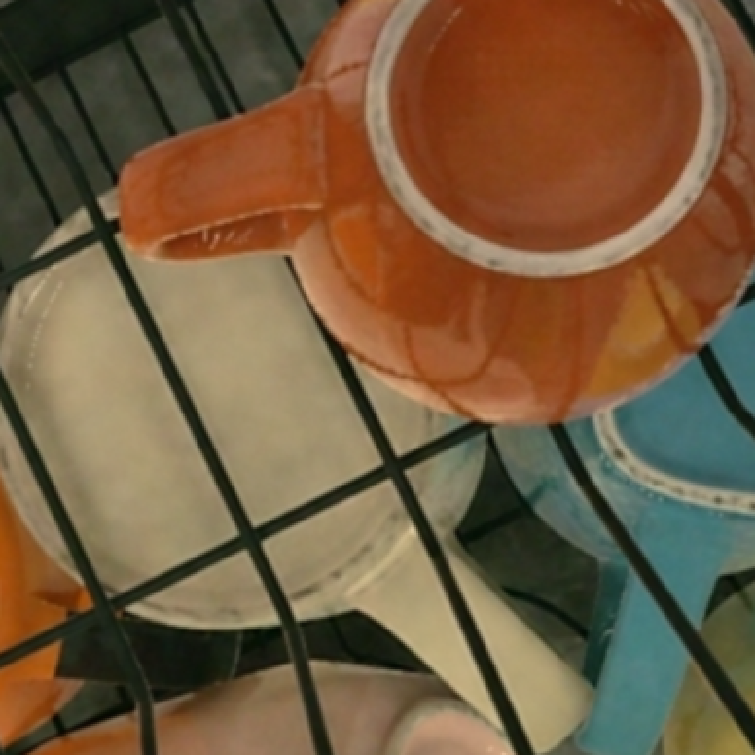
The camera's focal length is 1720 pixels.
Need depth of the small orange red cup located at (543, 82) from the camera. 0.185 m
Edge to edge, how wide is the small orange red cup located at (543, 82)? 0.062 m
